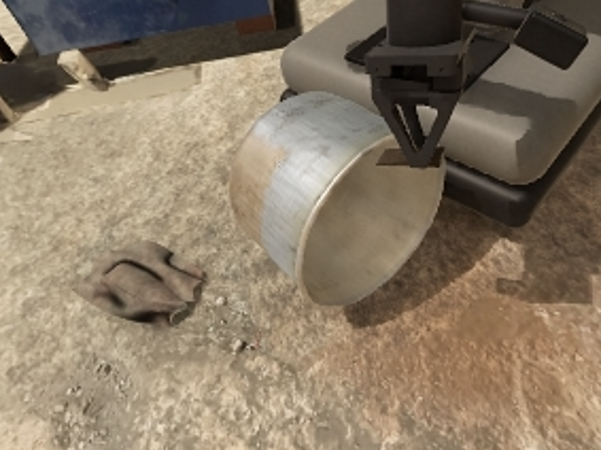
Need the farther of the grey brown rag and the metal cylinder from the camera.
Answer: The grey brown rag
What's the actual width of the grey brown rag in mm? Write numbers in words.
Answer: One hundred thirty-six millimetres
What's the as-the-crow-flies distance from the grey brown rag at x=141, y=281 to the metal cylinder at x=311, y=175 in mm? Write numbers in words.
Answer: Three hundred fifty-seven millimetres
